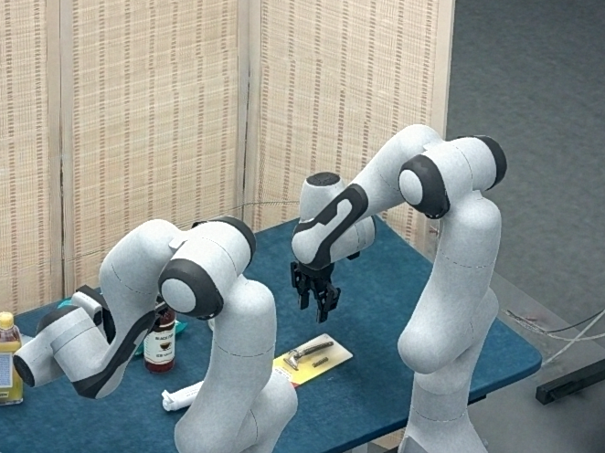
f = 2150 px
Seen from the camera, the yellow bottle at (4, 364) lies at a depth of 14.2 feet.
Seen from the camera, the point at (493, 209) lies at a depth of 13.0 feet.
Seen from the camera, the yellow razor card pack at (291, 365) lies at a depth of 14.9 feet.
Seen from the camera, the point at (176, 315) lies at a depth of 15.4 feet.
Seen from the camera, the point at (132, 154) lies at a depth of 16.3 feet.
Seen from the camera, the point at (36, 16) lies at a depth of 15.2 feet.
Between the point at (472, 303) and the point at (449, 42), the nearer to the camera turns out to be the point at (472, 303).
